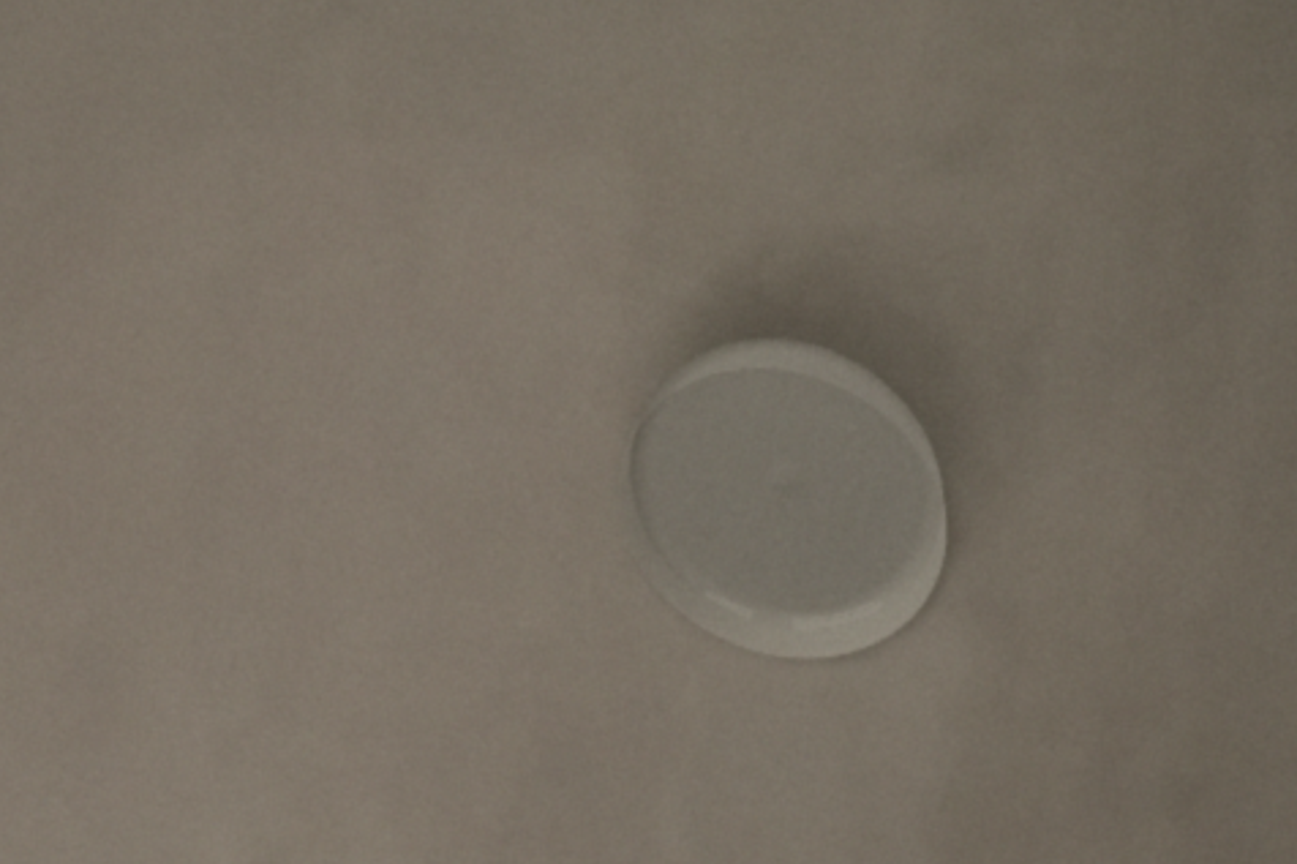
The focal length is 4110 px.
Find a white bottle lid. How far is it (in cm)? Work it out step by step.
Position in the image: (750, 502)
Edge pixels: (637, 424), (938, 574)
Apparent span = √((938 - 637)² + (574 - 424)²) = 336 px
Real span ≈ 2.9 cm
Distance from the camera = focal length · real span / apparent span = 4110 · 2.9 / 336 = 35.5 cm
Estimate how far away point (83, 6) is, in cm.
37.2
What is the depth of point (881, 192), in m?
0.373
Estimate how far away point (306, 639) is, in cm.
35.5
